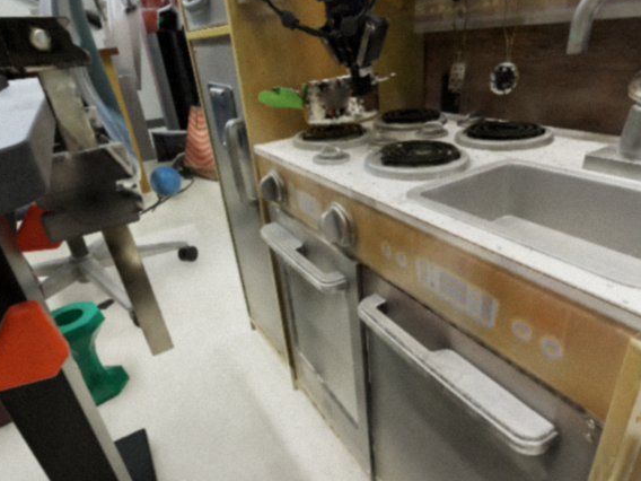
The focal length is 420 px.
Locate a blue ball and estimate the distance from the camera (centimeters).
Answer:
[170, 183], 224.7 centimeters

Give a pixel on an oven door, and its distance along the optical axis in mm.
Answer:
(312, 316), 761 mm

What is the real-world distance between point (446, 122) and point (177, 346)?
2.940ft

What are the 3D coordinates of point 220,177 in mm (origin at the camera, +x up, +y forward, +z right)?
(146, 991, -232)

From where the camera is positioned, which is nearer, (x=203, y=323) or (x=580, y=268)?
(x=580, y=268)

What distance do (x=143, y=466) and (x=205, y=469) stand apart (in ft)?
0.37

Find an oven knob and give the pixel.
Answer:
(328, 225)

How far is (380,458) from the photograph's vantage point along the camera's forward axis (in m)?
0.67

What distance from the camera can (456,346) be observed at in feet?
1.34

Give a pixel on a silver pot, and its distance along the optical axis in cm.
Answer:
(344, 106), 60.2 cm

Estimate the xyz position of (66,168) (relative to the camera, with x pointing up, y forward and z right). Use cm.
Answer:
(4.5, 27.3, -16.1)

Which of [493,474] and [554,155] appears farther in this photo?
[554,155]

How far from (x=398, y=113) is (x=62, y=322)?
873mm

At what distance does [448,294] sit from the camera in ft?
1.29

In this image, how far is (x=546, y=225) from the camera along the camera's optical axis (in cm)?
48.4

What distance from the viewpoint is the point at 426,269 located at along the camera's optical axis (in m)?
0.41

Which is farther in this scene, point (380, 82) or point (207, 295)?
point (207, 295)

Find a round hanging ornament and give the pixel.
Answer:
(495,72)

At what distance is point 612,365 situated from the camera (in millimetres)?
269

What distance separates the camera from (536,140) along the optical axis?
0.55 m

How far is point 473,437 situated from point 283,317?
0.51m

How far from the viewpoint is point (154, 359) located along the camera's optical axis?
1121 millimetres
